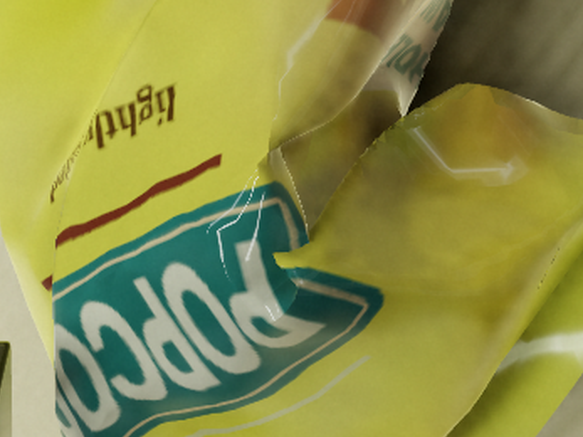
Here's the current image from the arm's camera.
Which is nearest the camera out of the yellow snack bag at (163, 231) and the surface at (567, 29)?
yellow snack bag at (163, 231)

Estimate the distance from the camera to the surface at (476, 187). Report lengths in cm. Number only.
14.9

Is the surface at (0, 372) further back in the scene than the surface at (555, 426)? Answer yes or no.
no

